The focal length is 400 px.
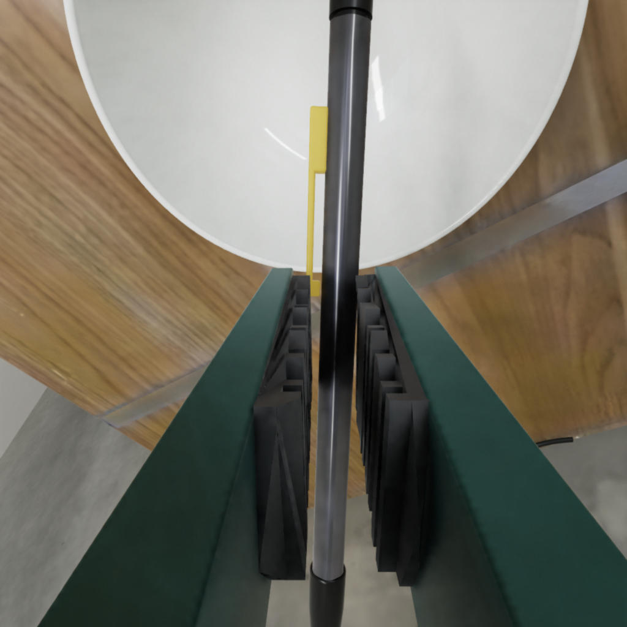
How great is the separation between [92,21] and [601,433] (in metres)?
0.42

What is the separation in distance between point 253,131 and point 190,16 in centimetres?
4.4

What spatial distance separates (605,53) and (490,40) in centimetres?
7.2

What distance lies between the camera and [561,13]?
0.11 metres

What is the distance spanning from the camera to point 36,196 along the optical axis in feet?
0.70

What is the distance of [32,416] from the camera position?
1.12 metres

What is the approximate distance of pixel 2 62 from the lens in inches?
6.82

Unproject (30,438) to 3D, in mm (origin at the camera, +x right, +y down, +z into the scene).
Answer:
(-711, 315, 1016)

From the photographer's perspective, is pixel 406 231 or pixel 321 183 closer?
pixel 406 231

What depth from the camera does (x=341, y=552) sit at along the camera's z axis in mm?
89

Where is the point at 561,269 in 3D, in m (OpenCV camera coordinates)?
(0.145, -0.026, 0.236)

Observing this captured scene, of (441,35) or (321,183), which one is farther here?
(321,183)

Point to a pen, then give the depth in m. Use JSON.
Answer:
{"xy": [348, 45], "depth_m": 0.067}

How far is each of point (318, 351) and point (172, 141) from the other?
17.2 centimetres

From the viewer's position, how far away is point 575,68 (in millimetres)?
170

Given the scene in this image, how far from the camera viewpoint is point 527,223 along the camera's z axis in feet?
0.71

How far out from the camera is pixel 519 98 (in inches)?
5.07

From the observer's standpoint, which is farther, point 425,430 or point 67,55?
point 67,55
